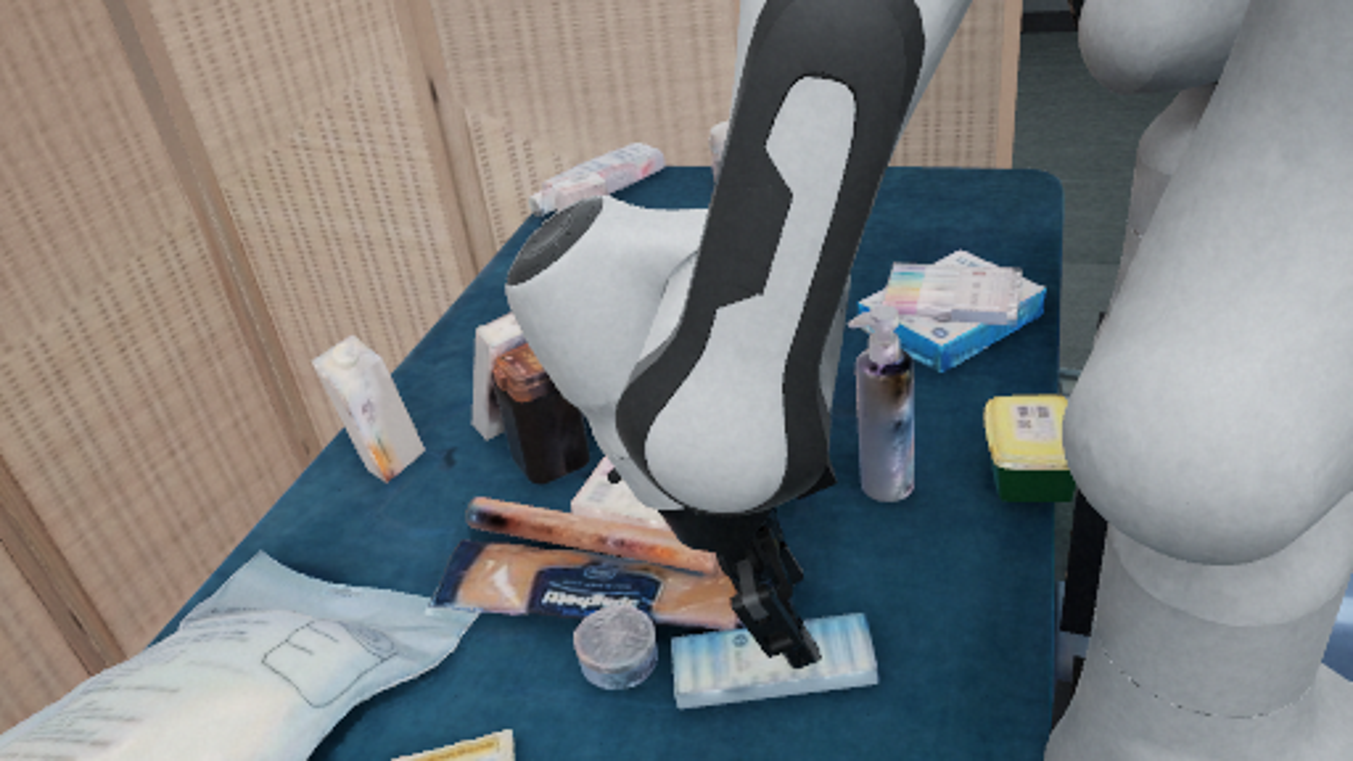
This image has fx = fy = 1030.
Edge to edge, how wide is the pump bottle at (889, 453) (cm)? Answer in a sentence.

Measured across, the pump bottle at (889, 453) comes to 4.4cm.

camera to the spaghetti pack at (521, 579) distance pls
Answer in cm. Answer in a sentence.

The distance from the camera to the spaghetti pack at (521, 579) is 83.5cm.

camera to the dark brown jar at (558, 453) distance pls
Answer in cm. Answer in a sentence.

The estimated depth of the dark brown jar at (558, 453) from the camera is 95.3cm.

